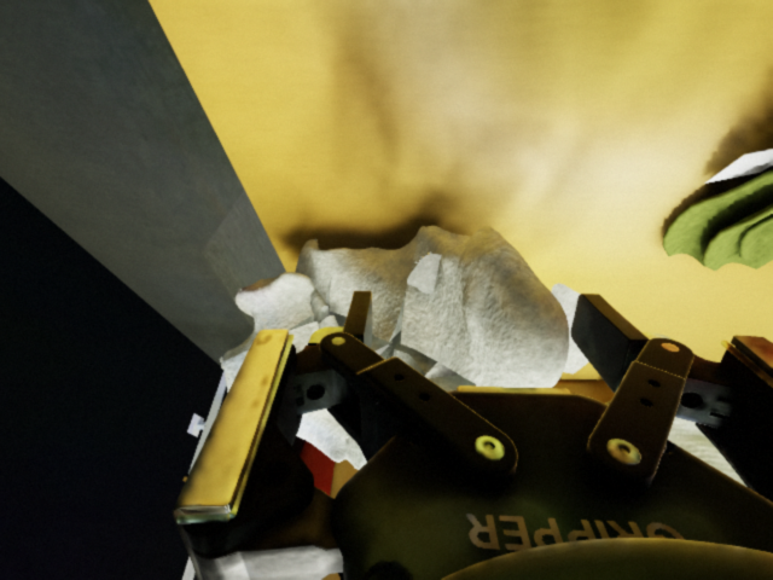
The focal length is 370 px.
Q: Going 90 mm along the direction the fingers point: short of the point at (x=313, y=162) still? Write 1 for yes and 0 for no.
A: 0
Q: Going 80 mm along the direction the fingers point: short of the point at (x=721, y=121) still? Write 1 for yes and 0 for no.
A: 0
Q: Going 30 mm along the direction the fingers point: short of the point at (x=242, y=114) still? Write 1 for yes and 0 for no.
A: 1
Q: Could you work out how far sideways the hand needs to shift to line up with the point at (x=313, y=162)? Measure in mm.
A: Left: 82 mm
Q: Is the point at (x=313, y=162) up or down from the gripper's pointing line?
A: Up
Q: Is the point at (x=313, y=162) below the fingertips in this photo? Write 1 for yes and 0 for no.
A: 0
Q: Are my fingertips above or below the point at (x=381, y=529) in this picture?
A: Above
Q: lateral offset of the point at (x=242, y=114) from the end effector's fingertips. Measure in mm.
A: Left: 113 mm
